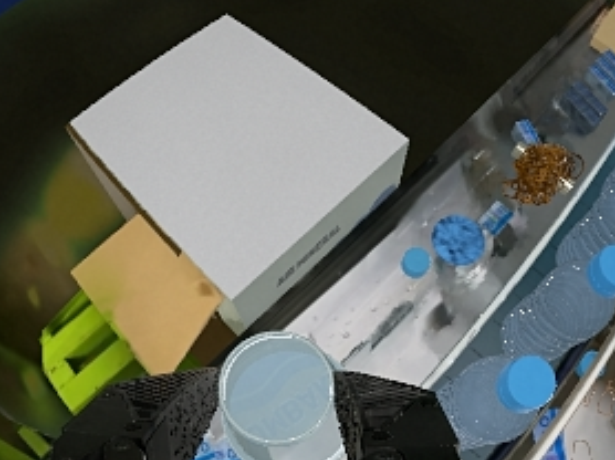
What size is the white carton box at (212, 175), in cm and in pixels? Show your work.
Actual size ~ 37.4 cm
Endpoints: (86, 293), (320, 75)
Size in pixels = sqrt((320 - 86)**2 + (293 - 75)**2) = 320 px
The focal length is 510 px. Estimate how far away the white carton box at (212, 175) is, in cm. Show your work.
Distance = focal length * actual size / size in pixels = 510 * 37.4 / 320 = 59.6 cm
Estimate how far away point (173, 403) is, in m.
0.14
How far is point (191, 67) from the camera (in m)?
0.60
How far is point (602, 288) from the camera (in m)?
0.31
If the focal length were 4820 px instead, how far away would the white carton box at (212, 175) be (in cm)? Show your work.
Distance = focal length * actual size / size in pixels = 4820 * 37.4 / 320 = 563.3 cm
